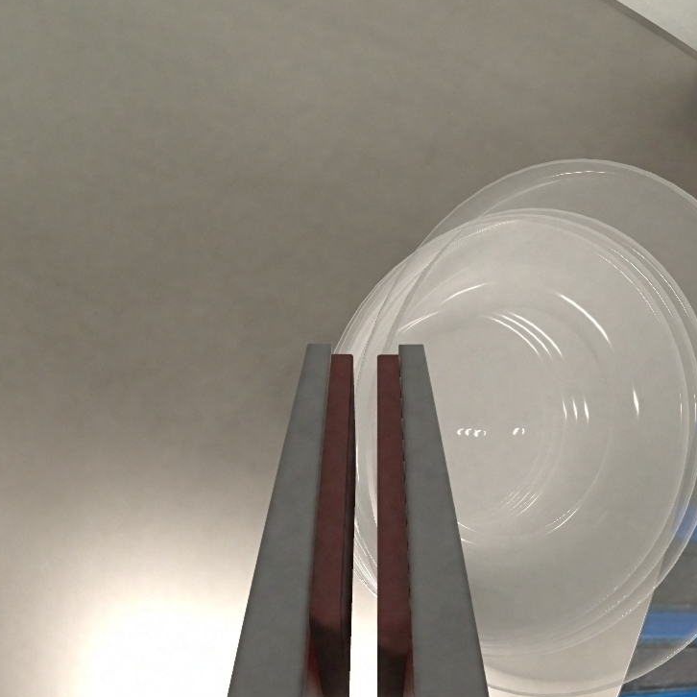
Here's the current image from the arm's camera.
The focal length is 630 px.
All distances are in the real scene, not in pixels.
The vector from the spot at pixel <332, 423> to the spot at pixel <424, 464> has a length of 0.5 inches.
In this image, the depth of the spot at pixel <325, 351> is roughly 3.4 inches.
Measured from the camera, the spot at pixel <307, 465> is 2.8 inches away.
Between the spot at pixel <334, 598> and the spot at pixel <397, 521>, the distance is 0.4 inches.
